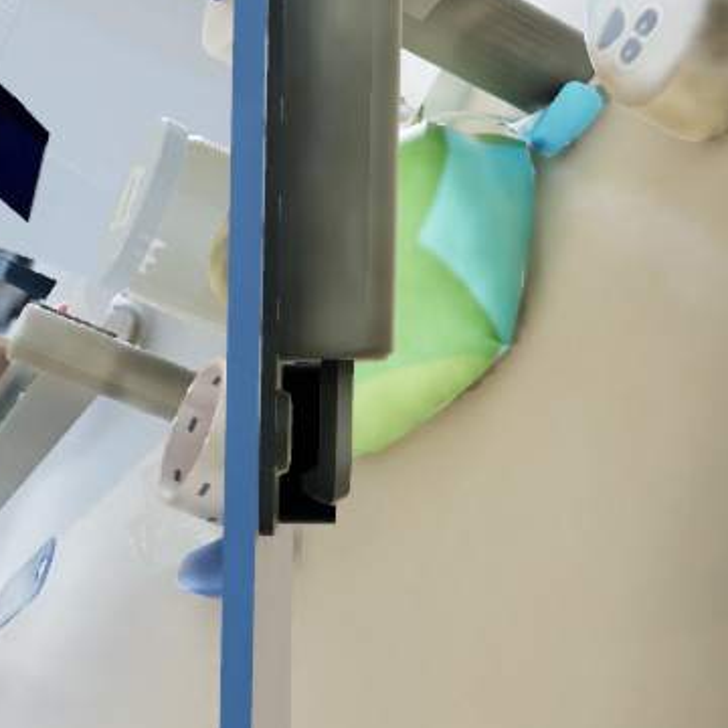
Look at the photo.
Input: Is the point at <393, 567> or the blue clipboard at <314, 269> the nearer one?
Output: the blue clipboard at <314, 269>
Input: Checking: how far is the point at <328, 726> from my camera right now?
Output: 21.4 inches
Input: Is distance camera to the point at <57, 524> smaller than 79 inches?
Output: yes
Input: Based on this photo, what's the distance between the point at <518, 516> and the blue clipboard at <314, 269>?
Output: 15.5 inches
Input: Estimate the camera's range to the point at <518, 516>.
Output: 18.6 inches
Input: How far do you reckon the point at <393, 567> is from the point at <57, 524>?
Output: 29.6 inches
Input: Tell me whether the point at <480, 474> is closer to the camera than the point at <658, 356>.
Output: no
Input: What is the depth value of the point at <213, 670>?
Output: 27.4 inches
